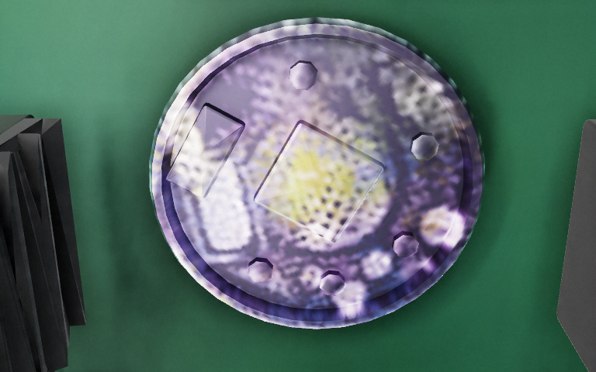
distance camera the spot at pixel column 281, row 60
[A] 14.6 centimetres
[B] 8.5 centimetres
B
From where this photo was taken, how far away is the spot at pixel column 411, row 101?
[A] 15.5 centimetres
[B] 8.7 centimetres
B
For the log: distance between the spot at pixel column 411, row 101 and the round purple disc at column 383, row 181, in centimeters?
1.1 centimetres
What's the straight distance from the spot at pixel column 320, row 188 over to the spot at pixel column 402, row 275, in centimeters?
1.8 centimetres
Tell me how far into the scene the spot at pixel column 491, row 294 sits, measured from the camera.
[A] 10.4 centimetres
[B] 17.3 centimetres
A
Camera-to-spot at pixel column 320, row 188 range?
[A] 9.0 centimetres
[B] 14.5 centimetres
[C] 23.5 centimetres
A
